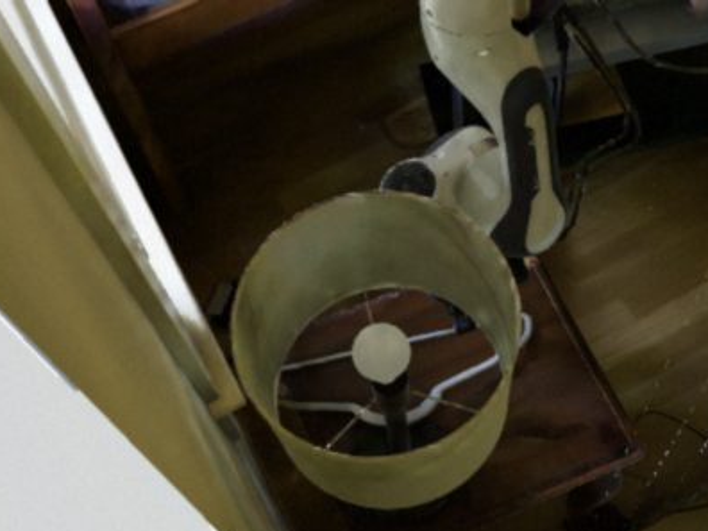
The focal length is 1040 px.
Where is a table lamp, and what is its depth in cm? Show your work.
Location: (376, 245)
Edges: (273, 232), (491, 450)
Span in the image = √((491 - 273)² + (450 - 232)²) = 308 px
Physical span ≈ 31.5 cm
Depth = focal length × physical span / span in the image = 1040 × 31.5 / 308 = 106.4 cm
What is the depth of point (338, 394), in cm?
147.5
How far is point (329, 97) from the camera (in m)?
2.31
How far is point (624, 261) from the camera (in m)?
2.11
